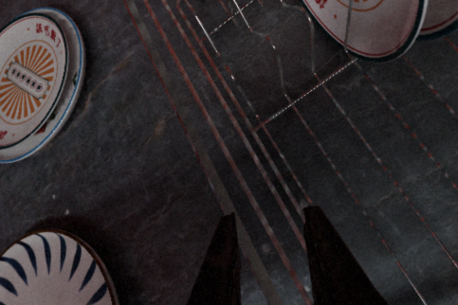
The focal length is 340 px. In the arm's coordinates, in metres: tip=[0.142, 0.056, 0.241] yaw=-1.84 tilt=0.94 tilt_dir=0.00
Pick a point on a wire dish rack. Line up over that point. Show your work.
Wire dish rack: at (277, 304)
Spot straight below the gripper: (345, 212)
Error right in the image ≈ -0.027 m
Error up in the image ≈ -0.042 m
Image right, in the arm's axes = (cos(yaw), sin(yaw)) = (cos(-1.84), sin(-1.84)) = (-0.266, -0.964)
Image up, in the arm's axes = (-sin(yaw), cos(yaw)) = (0.964, -0.266)
Move = error right · image right + error up · image up = -0.027 · (-0.266, -0.964) + (-0.042) · (0.964, -0.266) = (-0.033, 0.037) m
New position = tip + move = (0.142, 0.056) + (-0.033, 0.037) = (0.109, 0.093) m
Distance to move = √((-0.033)² + 0.037²) = 0.050 m
Lined up to begin with (within 0.02 m)? 0.050 ≥ 0.02, so no
